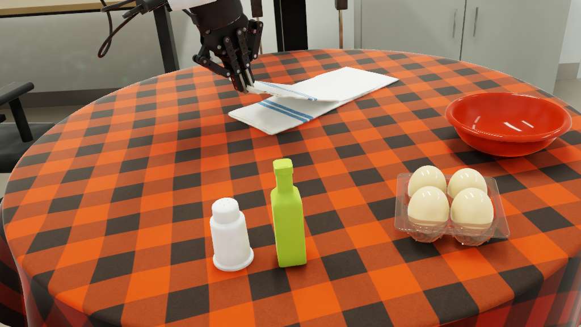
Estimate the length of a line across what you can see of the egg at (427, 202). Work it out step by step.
Actual span ≈ 4.1 cm
Opposite edges: (409, 202), (448, 204)
Apparent span = √((448 - 409)² + (204 - 202)²) = 39 px
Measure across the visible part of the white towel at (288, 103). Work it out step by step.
Actual span ≈ 28.1 cm
Opposite edges: (228, 113), (373, 91)
Apparent span = √((373 - 228)² + (113 - 91)²) = 147 px
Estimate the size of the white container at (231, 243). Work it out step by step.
Actual span ≈ 7.9 cm
Opposite edges: (228, 197), (234, 271)
Apparent span = √((234 - 228)² + (271 - 197)²) = 74 px
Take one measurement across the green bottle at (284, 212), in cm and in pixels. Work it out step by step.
Actual span ≈ 3.0 cm
Opposite edges: (272, 214), (302, 210)
Apparent span = √((302 - 272)² + (214 - 210)²) = 30 px
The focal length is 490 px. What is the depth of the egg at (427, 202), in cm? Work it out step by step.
Distance from the camera = focal length · actual span / apparent span = 490 · 4.1 / 39 = 51.5 cm
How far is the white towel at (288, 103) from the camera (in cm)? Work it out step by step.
Distance from the camera = focal length · actual span / apparent span = 490 · 28.1 / 147 = 93.7 cm
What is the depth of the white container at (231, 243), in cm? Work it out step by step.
Distance from the camera = focal length · actual span / apparent span = 490 · 7.9 / 74 = 52.3 cm
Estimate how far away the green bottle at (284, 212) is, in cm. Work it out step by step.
Distance from the camera = focal length · actual span / apparent span = 490 · 3.0 / 30 = 49.0 cm
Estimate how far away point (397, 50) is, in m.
2.48
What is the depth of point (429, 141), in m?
0.74
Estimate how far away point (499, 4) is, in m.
2.36
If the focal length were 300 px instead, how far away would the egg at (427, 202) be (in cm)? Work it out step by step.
Distance from the camera = focal length · actual span / apparent span = 300 · 4.1 / 39 = 31.5 cm
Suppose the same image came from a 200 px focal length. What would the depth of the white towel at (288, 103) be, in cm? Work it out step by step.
Distance from the camera = focal length · actual span / apparent span = 200 · 28.1 / 147 = 38.2 cm
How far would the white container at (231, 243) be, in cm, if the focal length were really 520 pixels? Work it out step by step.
Distance from the camera = focal length · actual span / apparent span = 520 · 7.9 / 74 = 55.5 cm
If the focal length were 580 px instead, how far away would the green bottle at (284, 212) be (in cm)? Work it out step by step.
Distance from the camera = focal length · actual span / apparent span = 580 · 3.0 / 30 = 58.0 cm
